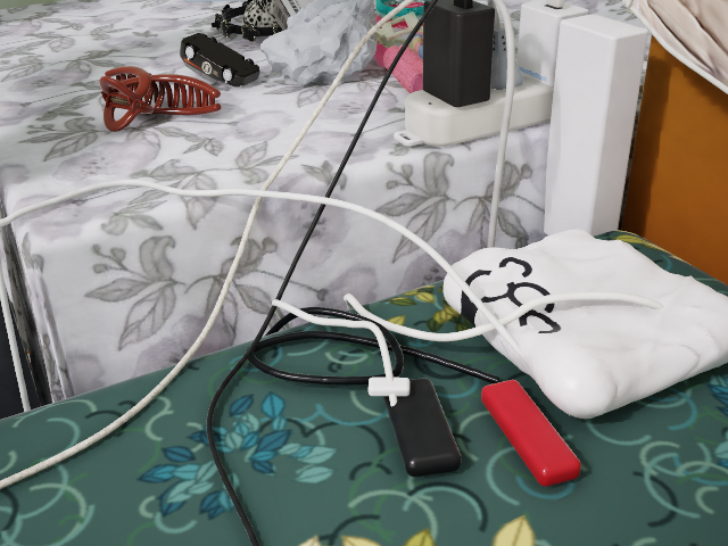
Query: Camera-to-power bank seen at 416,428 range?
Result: roughly 0.414 m
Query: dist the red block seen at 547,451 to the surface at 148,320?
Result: roughly 0.275 m
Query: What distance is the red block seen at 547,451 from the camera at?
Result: roughly 0.399 m
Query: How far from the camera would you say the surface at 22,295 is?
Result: roughly 0.596 m
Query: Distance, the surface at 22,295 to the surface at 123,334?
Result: roughly 0.113 m
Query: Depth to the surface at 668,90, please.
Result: roughly 0.586 m
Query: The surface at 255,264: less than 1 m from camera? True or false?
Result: true
